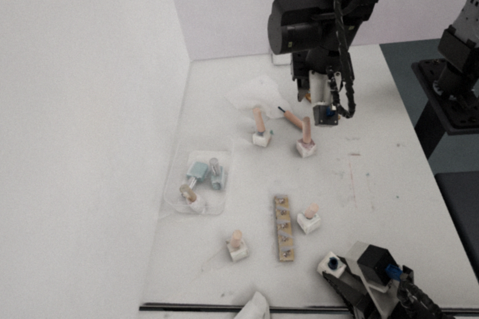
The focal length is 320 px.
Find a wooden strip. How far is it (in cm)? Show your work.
Pixel: (280, 208)
Endpoints: (283, 194), (290, 261)
Size in the image = sqrt((290 - 283)^2 + (261 - 194)^2) = 67 px
Actual size: about 10.7 cm
Depth = focal length * actual size / size in the image = 320 * 10.7 / 67 = 51.1 cm
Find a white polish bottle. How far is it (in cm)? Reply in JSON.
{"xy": [237, 251], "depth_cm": 49.3}
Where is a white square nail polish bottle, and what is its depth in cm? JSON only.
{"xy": [326, 264], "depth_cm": 46.7}
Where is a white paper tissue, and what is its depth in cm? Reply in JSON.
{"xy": [270, 100], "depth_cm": 73.1}
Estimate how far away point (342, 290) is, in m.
0.42
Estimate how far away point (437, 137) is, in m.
0.75
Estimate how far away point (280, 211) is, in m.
0.55
